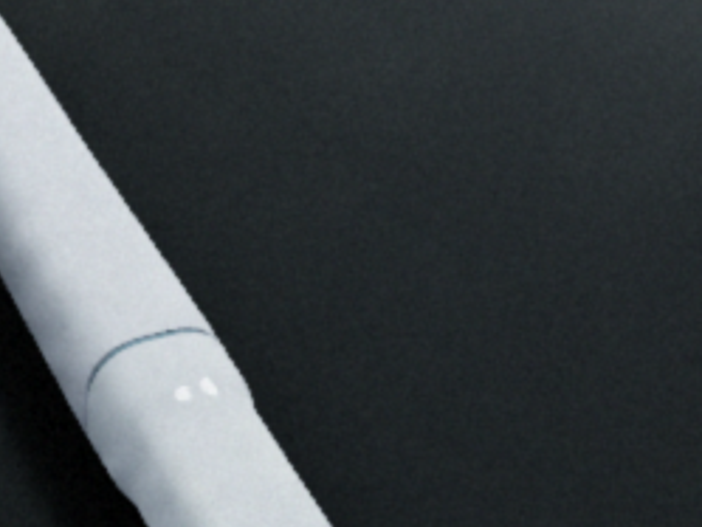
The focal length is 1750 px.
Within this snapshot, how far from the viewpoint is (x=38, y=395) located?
0.200 metres

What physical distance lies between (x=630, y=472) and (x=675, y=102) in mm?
85

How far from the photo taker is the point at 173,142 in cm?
24.5

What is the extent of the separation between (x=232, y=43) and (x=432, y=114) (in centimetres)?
3.5

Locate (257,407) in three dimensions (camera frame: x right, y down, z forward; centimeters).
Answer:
(-1.0, 1.6, 20.0)

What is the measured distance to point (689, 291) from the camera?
0.733ft

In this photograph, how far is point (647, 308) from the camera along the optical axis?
22.0 centimetres

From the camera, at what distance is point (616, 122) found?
0.257 m

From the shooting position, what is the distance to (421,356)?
0.209m

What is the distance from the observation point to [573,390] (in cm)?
20.6

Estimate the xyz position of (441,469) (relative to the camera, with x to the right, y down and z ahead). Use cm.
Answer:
(1.0, 2.3, 19.4)

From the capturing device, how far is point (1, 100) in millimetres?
220

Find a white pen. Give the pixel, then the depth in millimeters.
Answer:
(88, 291), 189 millimeters

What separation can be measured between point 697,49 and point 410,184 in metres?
0.065
